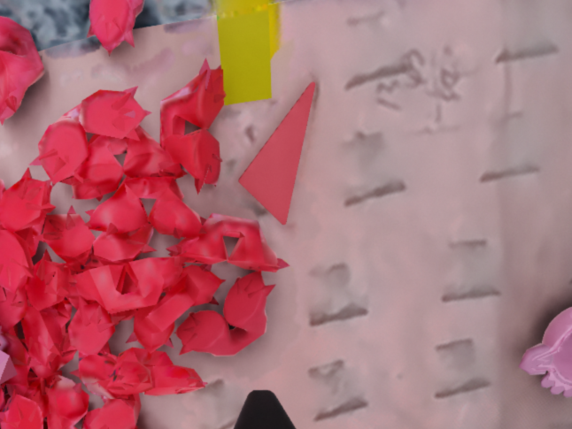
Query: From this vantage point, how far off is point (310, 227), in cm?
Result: 18.4 centimeters.
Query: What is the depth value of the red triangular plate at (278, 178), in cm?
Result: 17.8 centimeters.
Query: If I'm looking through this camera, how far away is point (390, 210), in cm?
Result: 18.5 centimeters.
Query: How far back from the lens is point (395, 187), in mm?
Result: 184 millimeters.
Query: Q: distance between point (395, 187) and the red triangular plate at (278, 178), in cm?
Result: 3.5 centimeters.
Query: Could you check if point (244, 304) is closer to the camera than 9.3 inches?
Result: Yes.
